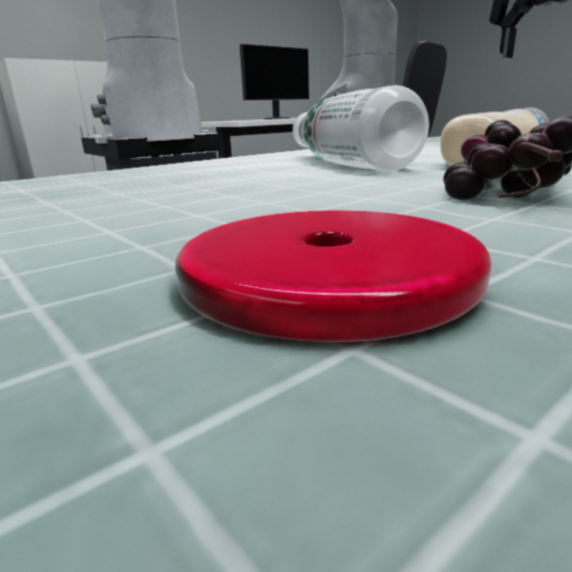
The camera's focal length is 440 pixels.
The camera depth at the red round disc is 0.122 m.
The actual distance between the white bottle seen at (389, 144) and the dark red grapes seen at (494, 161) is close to 0.141 m.
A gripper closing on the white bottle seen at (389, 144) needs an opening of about 0.067 m.
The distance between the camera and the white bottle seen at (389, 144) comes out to 0.363 m.
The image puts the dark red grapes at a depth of 0.235 m.
